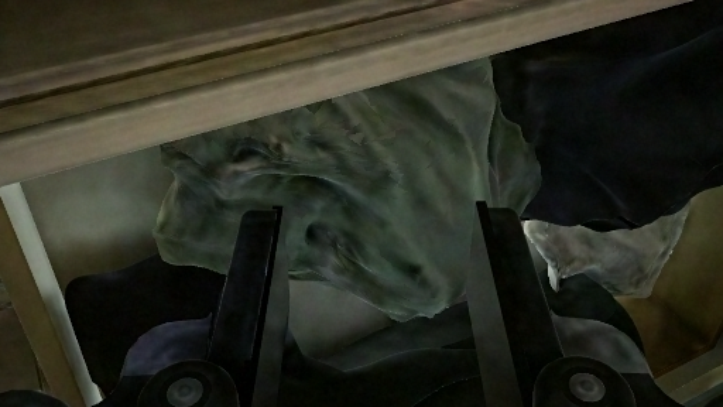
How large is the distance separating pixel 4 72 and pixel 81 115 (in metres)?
0.05

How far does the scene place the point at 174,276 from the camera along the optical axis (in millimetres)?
462

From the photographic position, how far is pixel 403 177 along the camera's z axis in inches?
14.39

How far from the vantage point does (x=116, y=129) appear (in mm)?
249

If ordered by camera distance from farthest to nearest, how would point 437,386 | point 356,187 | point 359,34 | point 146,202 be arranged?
point 437,386, point 146,202, point 356,187, point 359,34

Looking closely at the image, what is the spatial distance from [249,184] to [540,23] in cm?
16.1

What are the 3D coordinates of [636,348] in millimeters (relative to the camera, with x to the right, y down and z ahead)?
(39, 20, 102)

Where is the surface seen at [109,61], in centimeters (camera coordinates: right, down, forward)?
(-9.6, -5.4, 27.6)

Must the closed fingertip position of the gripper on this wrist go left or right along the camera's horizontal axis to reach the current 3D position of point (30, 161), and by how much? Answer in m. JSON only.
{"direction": "left", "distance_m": 0.113}

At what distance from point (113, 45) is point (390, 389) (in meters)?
0.36

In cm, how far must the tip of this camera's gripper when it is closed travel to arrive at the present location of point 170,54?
18.4

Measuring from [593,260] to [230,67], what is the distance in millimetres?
494

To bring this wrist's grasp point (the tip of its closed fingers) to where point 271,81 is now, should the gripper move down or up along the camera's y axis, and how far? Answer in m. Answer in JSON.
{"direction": "up", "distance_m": 0.053}

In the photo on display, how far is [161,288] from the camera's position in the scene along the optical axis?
0.46 m

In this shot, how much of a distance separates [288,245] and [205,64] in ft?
0.44

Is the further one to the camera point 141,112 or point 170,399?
point 141,112

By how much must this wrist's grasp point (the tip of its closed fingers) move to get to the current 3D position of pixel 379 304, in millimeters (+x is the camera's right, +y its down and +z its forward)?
(7, 47, 264)

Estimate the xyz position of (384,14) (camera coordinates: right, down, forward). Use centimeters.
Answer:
(1.1, -8.6, 33.0)

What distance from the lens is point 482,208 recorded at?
12.5 cm

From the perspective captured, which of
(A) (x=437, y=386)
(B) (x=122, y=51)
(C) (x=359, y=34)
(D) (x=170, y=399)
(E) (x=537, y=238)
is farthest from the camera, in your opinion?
(E) (x=537, y=238)

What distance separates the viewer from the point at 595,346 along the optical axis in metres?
0.10

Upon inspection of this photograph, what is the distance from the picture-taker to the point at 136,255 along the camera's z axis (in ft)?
1.64

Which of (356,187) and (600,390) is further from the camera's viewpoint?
(356,187)

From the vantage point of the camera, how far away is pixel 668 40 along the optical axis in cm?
40.6

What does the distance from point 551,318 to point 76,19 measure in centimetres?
26.1

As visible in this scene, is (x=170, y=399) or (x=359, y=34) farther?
(x=359, y=34)

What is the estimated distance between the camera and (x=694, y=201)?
71.0cm
